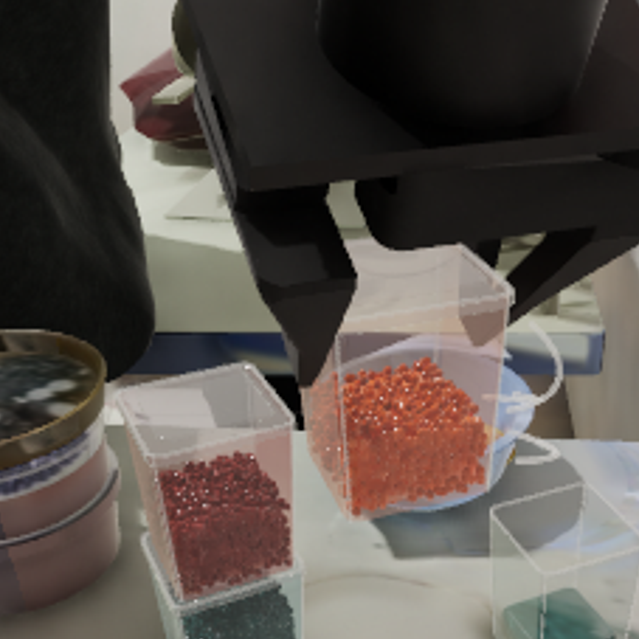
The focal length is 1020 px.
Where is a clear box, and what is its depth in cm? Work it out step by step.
Pixel: (567, 592)
Edge pixels: (493, 592), (638, 586)
Apparent span = √((638 - 493)² + (592 - 586)²) = 145 px
Real span ≈ 6.1 cm
Depth = focal length · real span / apparent span = 1020 · 6.1 / 145 = 42.9 cm
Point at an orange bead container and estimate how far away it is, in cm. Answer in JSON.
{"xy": [389, 406], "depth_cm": 27.0}
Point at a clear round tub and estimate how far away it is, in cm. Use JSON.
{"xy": [57, 474], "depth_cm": 43.6}
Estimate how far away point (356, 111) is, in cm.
19.6
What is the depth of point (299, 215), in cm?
21.9
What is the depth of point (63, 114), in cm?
65.0
